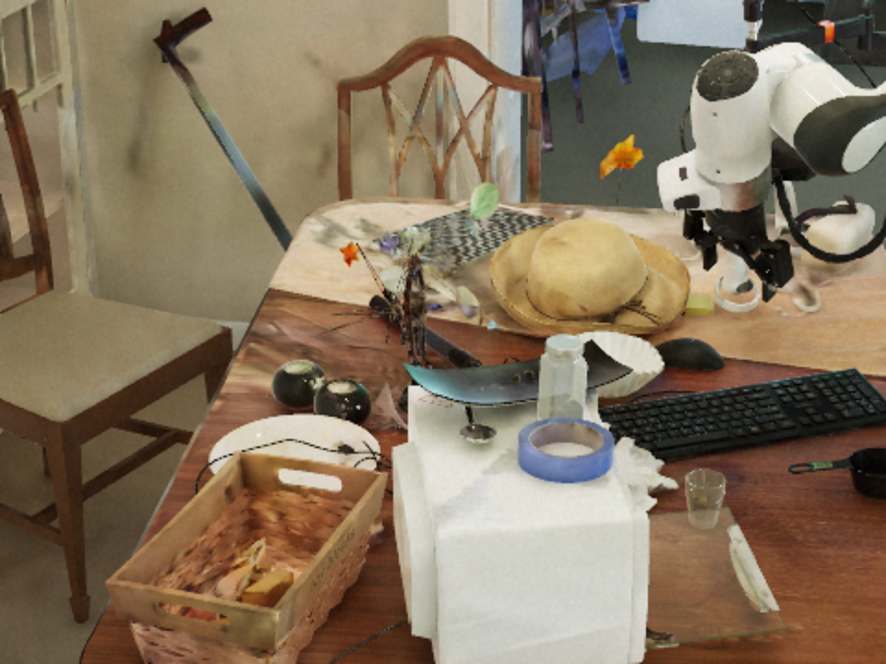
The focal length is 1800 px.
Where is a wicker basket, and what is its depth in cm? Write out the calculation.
Location: (203, 539)
Endpoints: (194, 497), (321, 623)
Span in the image = sqrt((321 - 194)**2 + (623 - 497)**2) = 179 px
True span ~ 20.9 cm
Distance from the camera = focal length * true span / span in the image = 1800 * 20.9 / 179 = 210.2 cm
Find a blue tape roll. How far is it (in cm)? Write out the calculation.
Location: (536, 463)
Endpoints: (516, 450), (614, 450)
Span in the image = 614 - 516 = 98 px
True span ~ 10.7 cm
Distance from the camera = focal length * true span / span in the image = 1800 * 10.7 / 98 = 196.5 cm
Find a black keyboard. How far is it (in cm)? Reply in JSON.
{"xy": [693, 426], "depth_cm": 247.5}
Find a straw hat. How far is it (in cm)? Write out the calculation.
Location: (550, 266)
Endpoints: (491, 278), (689, 273)
Span in the image = sqrt((689 - 491)**2 + (278 - 273)**2) = 198 px
True span ~ 31.9 cm
Distance from the camera = focal length * true span / span in the image = 1800 * 31.9 / 198 = 290.0 cm
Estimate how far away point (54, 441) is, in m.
3.20
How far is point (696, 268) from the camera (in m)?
3.02
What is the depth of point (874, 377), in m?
2.67
